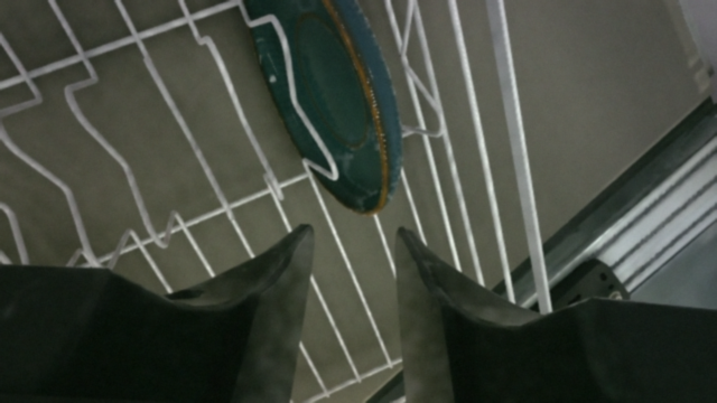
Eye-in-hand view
Estimate depth: the white wire dish rack at <183, 225>. I need it in cm. 25.7
Let me know the depth of the point at <496, 269>. I need it in cm. 36.9
Depth estimate for the point at <317, 307>, please. I need it in cm. 33.8
How far away does the point at <291, 88> sit from the point where this was shot, in cm? 19.7
What's the distance from my viewpoint to the point at <244, 217>, in cm? 29.5
Work out whether the point at <601, 291> or the point at <35, 29> is the more distant one. point at <601, 291>
What's the depth of the point at <443, 95> in this frame, in cm? 29.7
Any idea how far the point at <317, 307> is from the white wire dish rack at <183, 225>, in cm? 13.5
